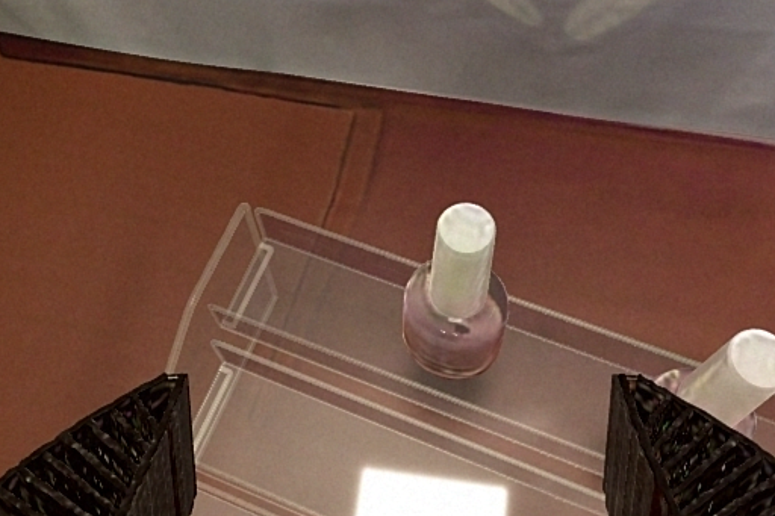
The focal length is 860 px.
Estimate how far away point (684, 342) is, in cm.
35.2
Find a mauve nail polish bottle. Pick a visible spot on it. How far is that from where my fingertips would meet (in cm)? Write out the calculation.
Where the fingertips would meet: pixel (398, 409), depth ≈ 15.3 cm
Mauve nail polish bottle: pixel (442, 359), depth ≈ 26.8 cm
Forward = object depth - fingertip depth = 26.8 - 15.3 = 11.5 cm
Right of the fingertips ≈ 1.4 cm
Down from the fingertips ≈ 1.7 cm
Straight-line distance = √(forward² + right² + down²) = √(11.5² + 1.4² + 1.7²) = 11.7 cm
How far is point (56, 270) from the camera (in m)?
0.371
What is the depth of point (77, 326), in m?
0.359
